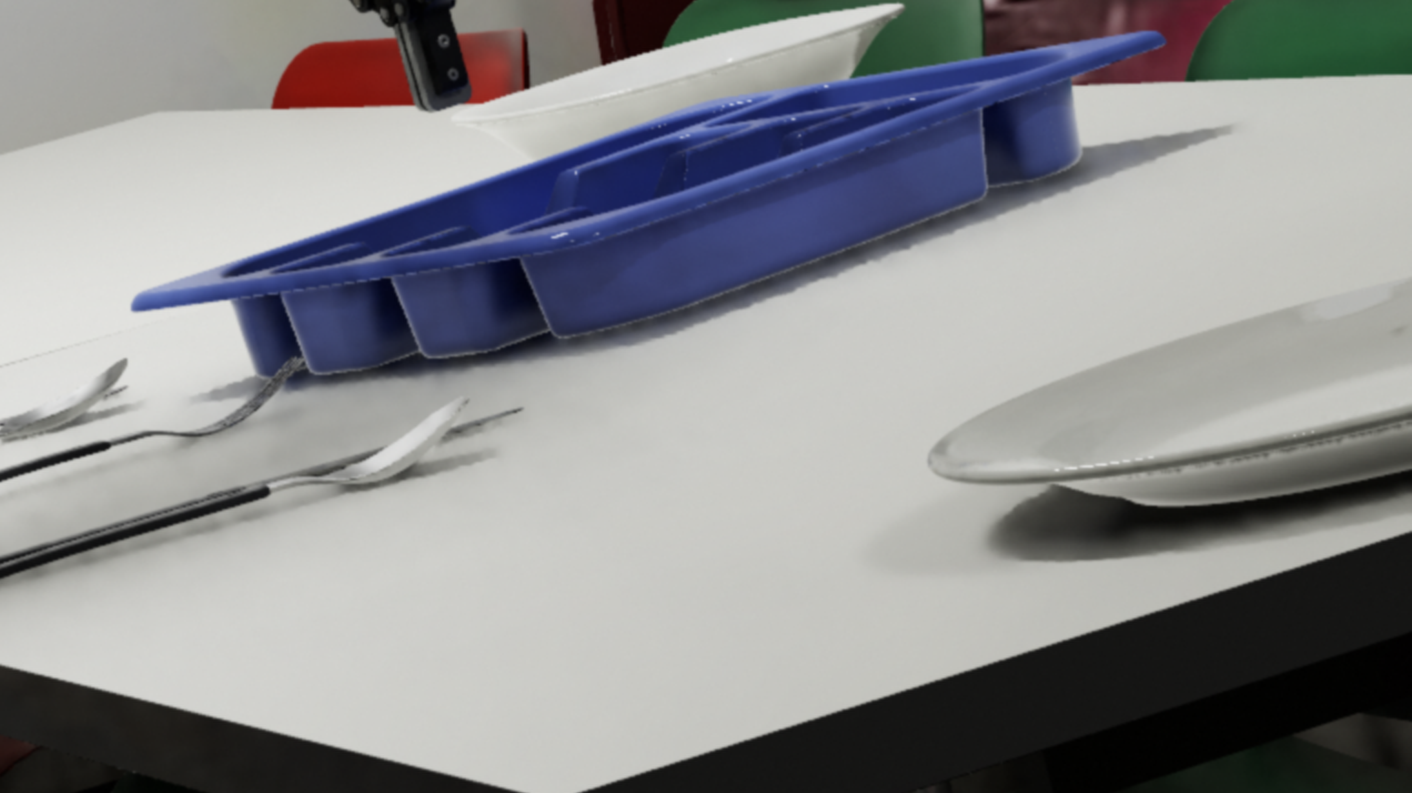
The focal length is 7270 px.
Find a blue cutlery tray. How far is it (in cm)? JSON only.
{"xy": [877, 159], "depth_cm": 283.5}
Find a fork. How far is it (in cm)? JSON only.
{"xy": [246, 411], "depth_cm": 277.3}
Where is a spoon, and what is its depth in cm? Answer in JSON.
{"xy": [437, 422], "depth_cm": 250.9}
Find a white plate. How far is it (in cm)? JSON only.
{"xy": [1265, 401], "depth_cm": 208.6}
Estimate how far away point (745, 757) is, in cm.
178.6
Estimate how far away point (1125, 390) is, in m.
2.094
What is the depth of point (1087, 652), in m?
1.813
